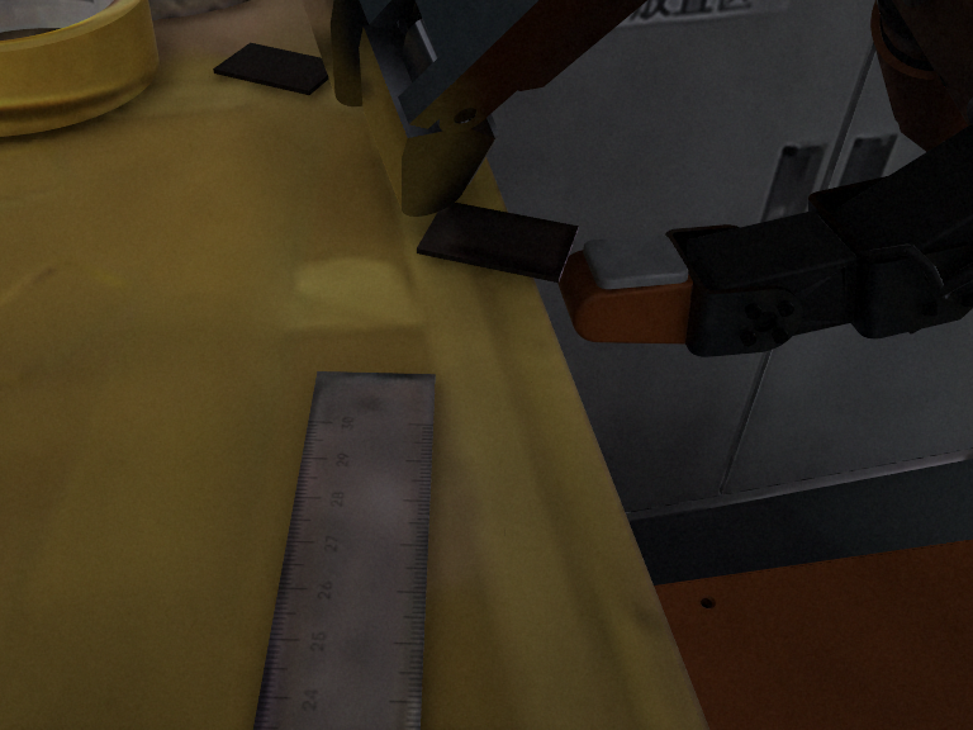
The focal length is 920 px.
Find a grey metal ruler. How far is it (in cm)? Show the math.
Position in the image: (381, 454)
Edge pixels: (285, 549), (428, 555)
Apparent span = sqrt((428 - 285)**2 + (555 - 549)**2) = 143 px
Physical span ~ 2.6 cm
Depth = focal length * physical span / apparent span = 920 * 2.6 / 143 = 16.7 cm
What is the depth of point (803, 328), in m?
0.246
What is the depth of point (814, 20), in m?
0.719
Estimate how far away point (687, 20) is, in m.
0.695
